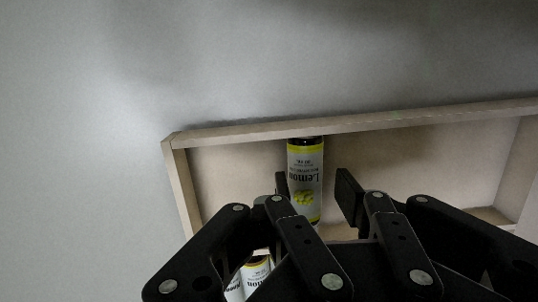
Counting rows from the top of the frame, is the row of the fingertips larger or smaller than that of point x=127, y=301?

The row number is smaller for the fingertips.

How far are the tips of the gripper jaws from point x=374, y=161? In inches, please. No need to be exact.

About 2 in straight-line.

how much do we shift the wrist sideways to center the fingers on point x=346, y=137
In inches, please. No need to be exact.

1 in right or so.

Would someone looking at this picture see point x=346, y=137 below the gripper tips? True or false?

False.

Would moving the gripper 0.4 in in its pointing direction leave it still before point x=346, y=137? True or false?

true

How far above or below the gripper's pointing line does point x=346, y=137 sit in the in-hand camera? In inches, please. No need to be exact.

Jog 1 in up.

